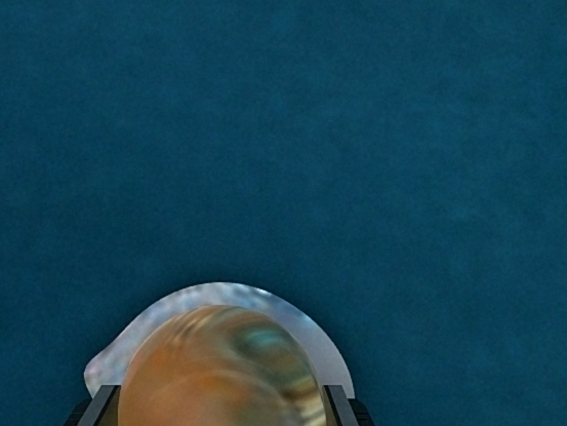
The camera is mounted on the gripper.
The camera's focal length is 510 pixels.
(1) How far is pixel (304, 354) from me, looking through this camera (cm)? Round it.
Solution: 18
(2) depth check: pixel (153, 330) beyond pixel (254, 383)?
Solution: yes
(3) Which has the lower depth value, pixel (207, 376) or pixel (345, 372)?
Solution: pixel (207, 376)
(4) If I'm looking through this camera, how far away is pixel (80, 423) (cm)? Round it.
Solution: 15
